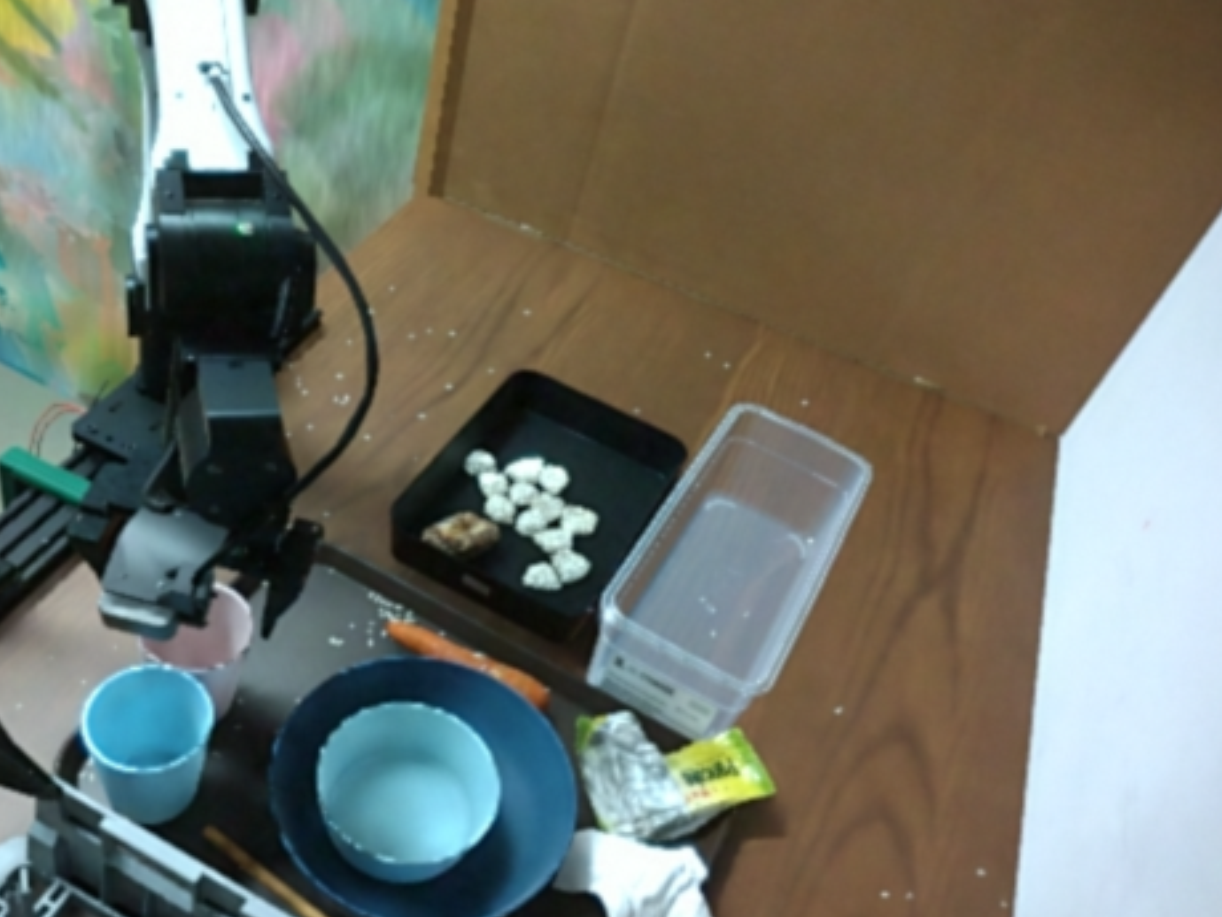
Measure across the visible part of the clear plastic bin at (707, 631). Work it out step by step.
Real size ≈ 13.5 cm
Edges: (645, 532), (807, 613)
Apparent size = √((807 - 645)² + (613 - 532)²) = 181 px
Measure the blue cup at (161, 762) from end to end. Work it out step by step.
Real size ≈ 9.8 cm
Edges: (131, 670), (178, 813)
Apparent size = √((178 - 131)² + (813 - 670)²) = 151 px
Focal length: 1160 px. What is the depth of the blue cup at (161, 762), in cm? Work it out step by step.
Depth = focal length · real size / apparent size = 1160 · 9.8 / 151 = 75.3 cm
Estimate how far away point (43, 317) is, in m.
2.02
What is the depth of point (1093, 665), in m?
0.90
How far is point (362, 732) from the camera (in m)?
0.79
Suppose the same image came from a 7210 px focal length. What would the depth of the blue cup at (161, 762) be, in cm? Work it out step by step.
Depth = focal length · real size / apparent size = 7210 · 9.8 / 151 = 467.9 cm
